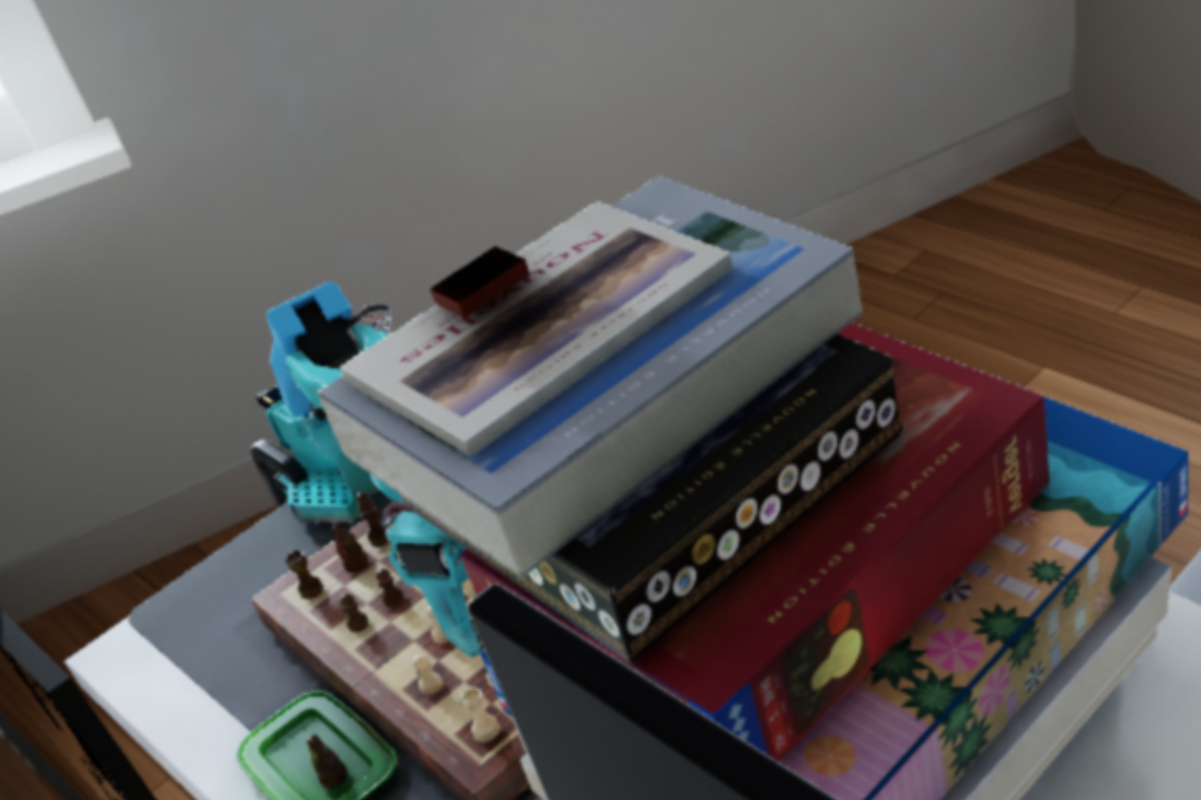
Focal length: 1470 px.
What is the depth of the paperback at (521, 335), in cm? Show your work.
Real size ≈ 17.9 cm
Edge pixels: (400, 414), (681, 233)
Size in the image = sqrt((681 - 400)^2 + (414 - 233)^2) = 334 px
Distance = focal length * real size / size in the image = 1470 * 17.9 / 334 = 78.8 cm
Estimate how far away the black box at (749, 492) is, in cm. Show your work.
Real size ≈ 21.0 cm
Edge pixels: (515, 581), (895, 438)
Size in the image = sqrt((895 - 515)^2 + (581 - 438)^2) = 406 px
Distance = focal length * real size / size in the image = 1470 * 21.0 / 406 = 76.0 cm
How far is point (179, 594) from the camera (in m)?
1.126
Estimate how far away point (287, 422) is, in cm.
114.9
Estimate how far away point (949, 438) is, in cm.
78.4
